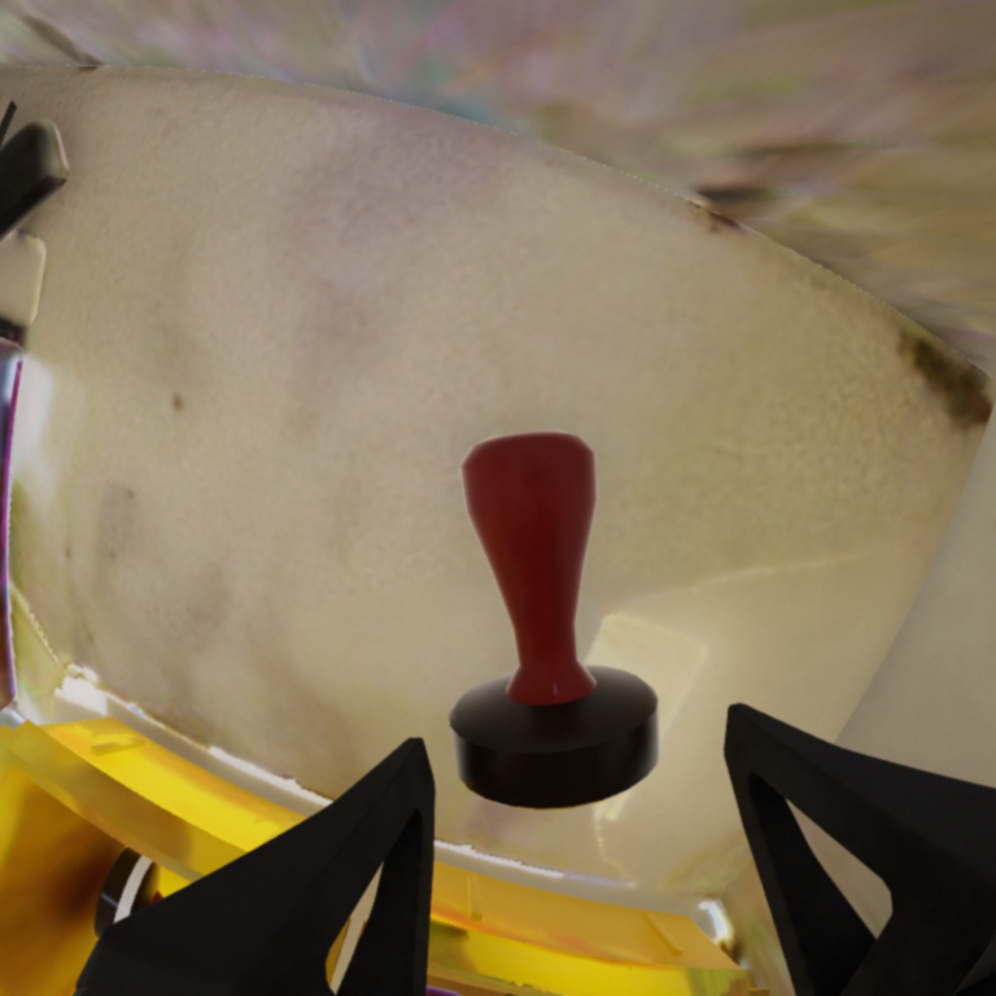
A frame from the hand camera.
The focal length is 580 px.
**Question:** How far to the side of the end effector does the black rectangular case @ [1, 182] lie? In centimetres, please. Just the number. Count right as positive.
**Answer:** -16.6

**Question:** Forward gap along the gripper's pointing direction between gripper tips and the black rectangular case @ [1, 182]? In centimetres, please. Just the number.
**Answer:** 3.9

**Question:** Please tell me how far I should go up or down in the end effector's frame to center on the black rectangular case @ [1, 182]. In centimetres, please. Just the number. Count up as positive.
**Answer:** 14.1

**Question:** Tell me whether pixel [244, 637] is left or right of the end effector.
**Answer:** left

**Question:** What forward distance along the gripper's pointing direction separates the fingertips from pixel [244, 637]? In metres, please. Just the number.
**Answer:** 0.037

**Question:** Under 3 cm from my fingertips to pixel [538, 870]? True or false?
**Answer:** false

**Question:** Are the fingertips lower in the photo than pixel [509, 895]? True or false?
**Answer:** false

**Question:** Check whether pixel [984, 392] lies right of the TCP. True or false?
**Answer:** true

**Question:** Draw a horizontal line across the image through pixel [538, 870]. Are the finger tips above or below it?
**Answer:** above

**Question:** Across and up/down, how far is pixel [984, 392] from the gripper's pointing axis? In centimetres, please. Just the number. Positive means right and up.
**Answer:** [11.1, 7.1]

